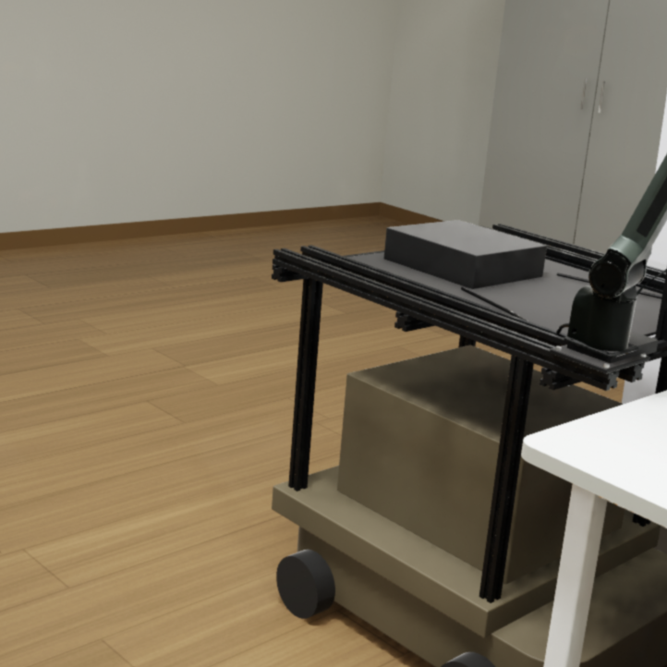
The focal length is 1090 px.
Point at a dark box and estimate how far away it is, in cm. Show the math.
Position in the image: (442, 251)
Endpoints: (386, 231), (542, 276)
Apparent size = √((542 - 386)² + (276 - 231)²) = 162 px
Physical size ≈ 34.5 cm
Depth = focal length × physical size / apparent size = 1090 × 34.5 / 162 = 232.1 cm
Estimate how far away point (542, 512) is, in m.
2.138
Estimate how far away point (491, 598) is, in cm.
204.2
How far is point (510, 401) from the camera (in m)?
1.939
